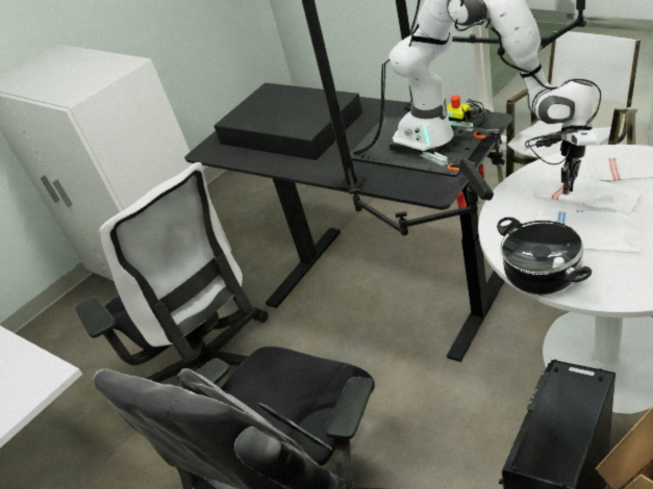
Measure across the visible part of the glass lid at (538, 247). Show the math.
True size ≈ 24.7 cm
Opposite edges: (499, 247), (582, 247)
Apparent size = 582 - 499 = 83 px
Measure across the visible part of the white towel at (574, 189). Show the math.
True size ≈ 34.6 cm
Opposite edges: (540, 183), (636, 201)
Apparent size = √((636 - 540)² + (201 - 183)²) = 98 px
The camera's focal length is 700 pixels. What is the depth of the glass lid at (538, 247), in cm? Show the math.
Distance from the camera = focal length · true size / apparent size = 700 · 24.7 / 83 = 208.3 cm
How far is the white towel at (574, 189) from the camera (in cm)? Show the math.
Distance from the camera = focal length · true size / apparent size = 700 · 34.6 / 98 = 247.1 cm
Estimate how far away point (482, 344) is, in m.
2.947
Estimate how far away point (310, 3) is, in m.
2.025
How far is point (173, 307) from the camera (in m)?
2.538
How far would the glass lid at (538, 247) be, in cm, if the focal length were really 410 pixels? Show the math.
Distance from the camera = focal length · true size / apparent size = 410 · 24.7 / 83 = 122.0 cm
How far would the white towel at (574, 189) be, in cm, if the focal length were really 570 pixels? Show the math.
Distance from the camera = focal length · true size / apparent size = 570 · 34.6 / 98 = 201.2 cm
